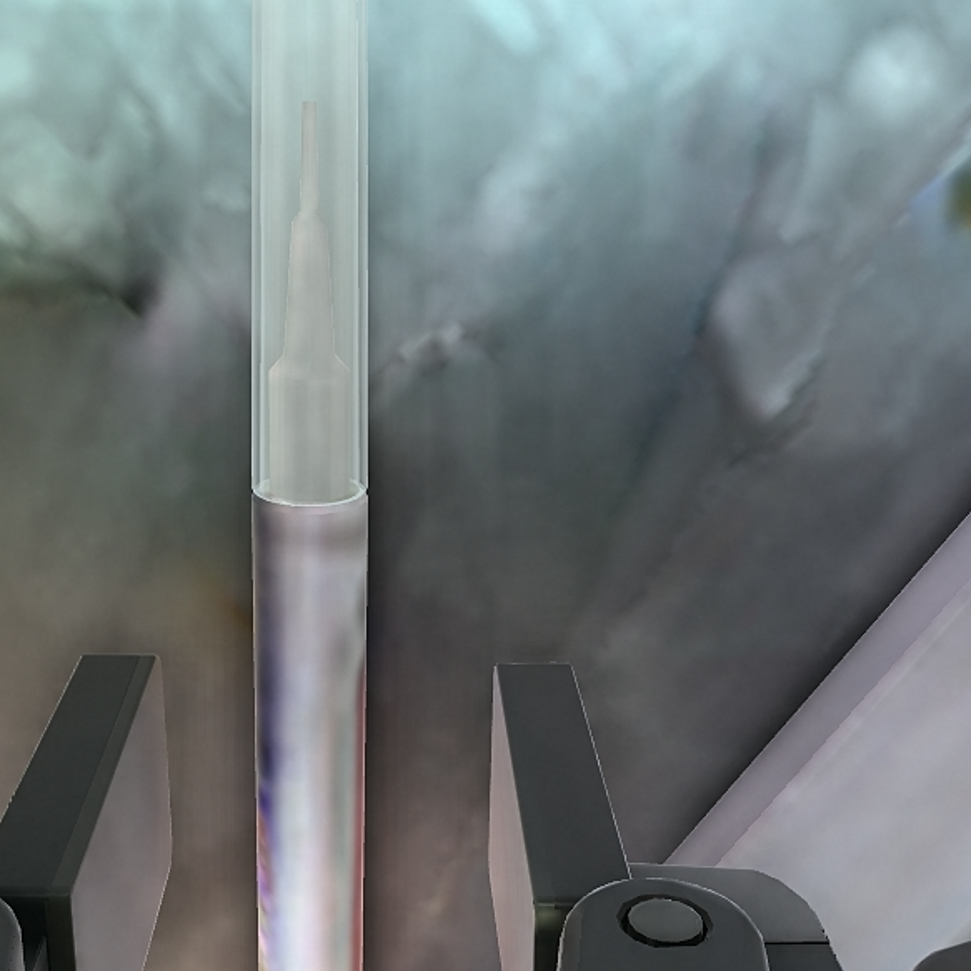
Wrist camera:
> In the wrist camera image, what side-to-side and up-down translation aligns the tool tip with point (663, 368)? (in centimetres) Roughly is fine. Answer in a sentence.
Shift it 3 cm to the right and 3 cm up.
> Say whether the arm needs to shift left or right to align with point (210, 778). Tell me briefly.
Point (210, 778)? left.
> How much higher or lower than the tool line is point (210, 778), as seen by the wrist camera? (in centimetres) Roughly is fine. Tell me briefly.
About 1 cm down.
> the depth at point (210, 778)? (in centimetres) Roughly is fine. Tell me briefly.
Roughly 15 cm from the viewpoint.
